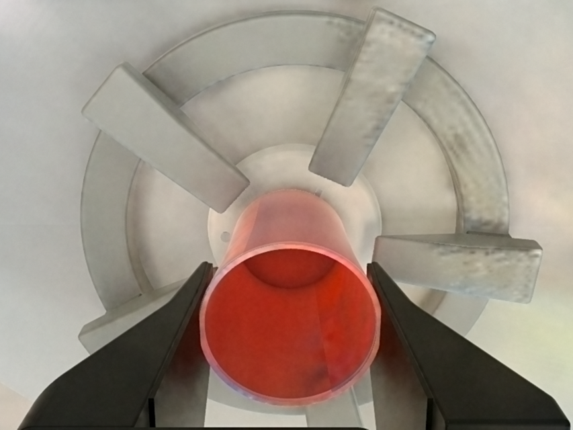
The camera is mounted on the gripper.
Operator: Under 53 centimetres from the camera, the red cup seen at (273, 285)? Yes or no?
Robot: Yes.
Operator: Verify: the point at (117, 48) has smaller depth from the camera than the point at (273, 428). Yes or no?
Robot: No.
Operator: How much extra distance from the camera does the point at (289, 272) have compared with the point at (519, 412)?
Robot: Roughly 10 centimetres.
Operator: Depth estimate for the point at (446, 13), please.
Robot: Roughly 21 centimetres.
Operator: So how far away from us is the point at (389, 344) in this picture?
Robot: Roughly 16 centimetres.
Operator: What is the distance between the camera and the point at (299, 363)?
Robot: Roughly 19 centimetres.
